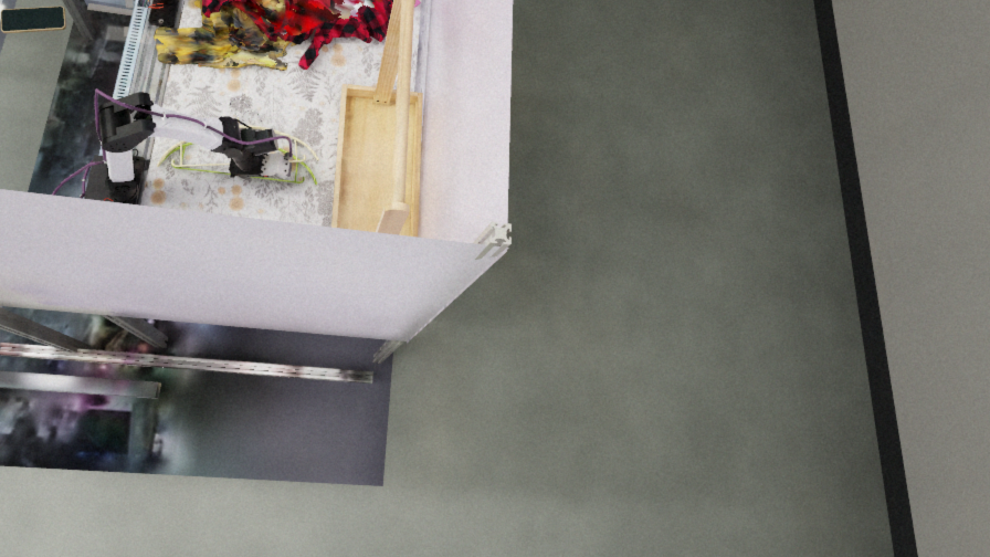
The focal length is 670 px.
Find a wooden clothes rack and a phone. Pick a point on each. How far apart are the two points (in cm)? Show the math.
Wooden clothes rack: at (393, 174), depth ≈ 131.6 cm
Phone: at (34, 16), depth ≈ 187.3 cm
Difference across the image ≈ 114.0 cm
Depth difference = 187.3 - 131.6 = 55.7 cm
Distance = sqrt(difference across the image^2 + depth difference^2) = sqrt(114.0^2 + 55.7^2) = 126.9 cm
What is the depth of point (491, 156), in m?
1.091
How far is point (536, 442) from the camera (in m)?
2.529
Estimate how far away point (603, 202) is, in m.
2.891
